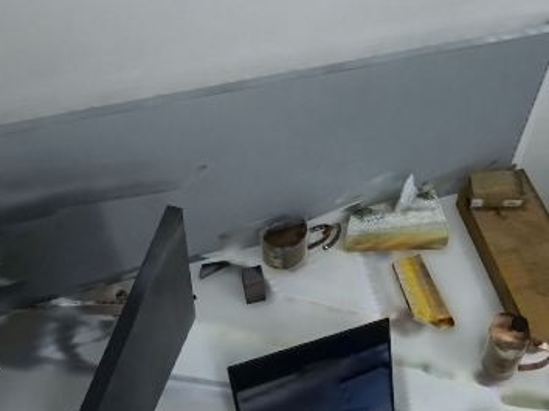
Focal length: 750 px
What distance separates the long cardboard box at 545,267 from the glass mug at 286,255? Round it.
0.6 m

Which is the more faraway one, the surface at 543,47 or the tissue box at 422,210?
The tissue box at 422,210

Let me know the depth of the long cardboard box at 545,267. Round it.
1.7 m

distance camera the surface at 422,351
Round it.
1.7 m

Give me the direct distance from the surface at 349,382 to the tissue box at 422,210. Round it.
0.5 m

From this vantage point, how far off is the glass mug at 286,255? Round it.
1.7 m

How far away does the yellow brown package at 410,279 sit from the point where this was shot? Round it.
1.8 m

What distance is the surface at 448,312 from the camera at? Round it.
1.7 m

